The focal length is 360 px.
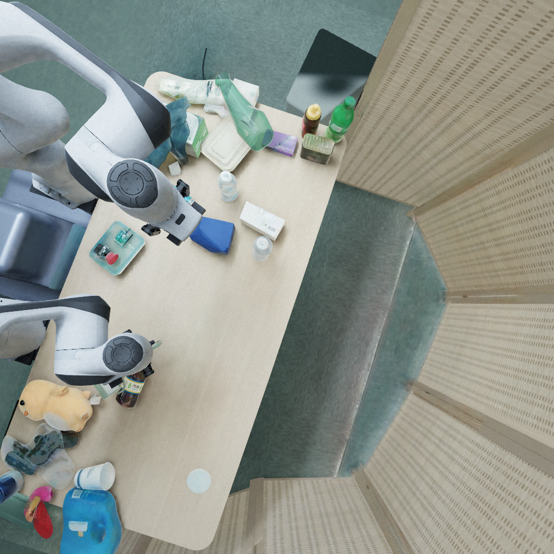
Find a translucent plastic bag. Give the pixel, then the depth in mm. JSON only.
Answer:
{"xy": [53, 455], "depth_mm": 1062}

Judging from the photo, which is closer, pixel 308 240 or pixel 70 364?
pixel 70 364

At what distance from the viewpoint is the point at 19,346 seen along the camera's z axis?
1039 millimetres

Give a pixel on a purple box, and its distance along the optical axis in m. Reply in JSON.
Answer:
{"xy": [283, 143], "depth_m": 1.174}

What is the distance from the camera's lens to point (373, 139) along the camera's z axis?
4.581 feet

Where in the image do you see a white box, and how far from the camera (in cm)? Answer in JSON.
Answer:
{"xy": [252, 211], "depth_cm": 111.7}

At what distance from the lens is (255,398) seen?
1.12 metres

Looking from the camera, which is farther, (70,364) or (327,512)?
(327,512)

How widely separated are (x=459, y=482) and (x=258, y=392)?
0.73 meters

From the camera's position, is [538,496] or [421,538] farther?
[421,538]

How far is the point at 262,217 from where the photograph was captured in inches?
43.94

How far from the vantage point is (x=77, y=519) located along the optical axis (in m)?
1.00

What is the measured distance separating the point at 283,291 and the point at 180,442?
1.812 ft

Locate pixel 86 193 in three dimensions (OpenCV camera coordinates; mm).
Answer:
(-583, -254, 1116)

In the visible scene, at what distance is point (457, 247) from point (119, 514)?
1620mm

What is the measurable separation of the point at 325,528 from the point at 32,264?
1.41m

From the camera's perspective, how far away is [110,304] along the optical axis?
1132 millimetres

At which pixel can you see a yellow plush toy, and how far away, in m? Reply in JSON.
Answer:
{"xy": [55, 401], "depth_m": 1.020}

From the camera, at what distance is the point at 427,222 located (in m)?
1.82

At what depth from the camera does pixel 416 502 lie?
1304 millimetres

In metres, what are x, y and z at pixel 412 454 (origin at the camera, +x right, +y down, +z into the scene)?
(0.560, 0.732, 1.507)
